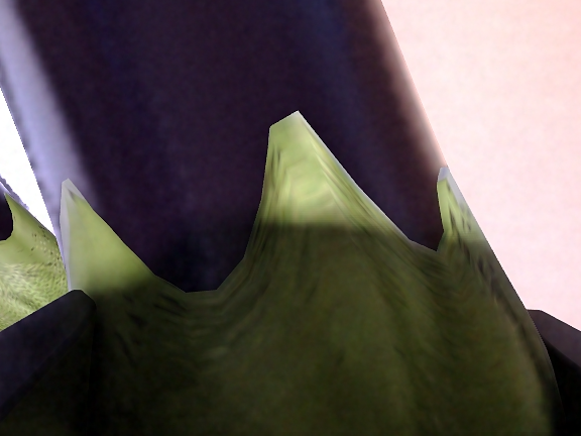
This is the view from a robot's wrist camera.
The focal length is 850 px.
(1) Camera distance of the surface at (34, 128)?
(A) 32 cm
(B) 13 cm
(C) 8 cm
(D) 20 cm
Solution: (B) 13 cm
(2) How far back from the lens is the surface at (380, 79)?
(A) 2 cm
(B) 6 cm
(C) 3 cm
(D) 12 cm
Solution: (D) 12 cm
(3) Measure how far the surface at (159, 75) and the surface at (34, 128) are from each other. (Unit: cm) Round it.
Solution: 3 cm
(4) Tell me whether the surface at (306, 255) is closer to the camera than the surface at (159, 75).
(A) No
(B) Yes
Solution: (B) Yes
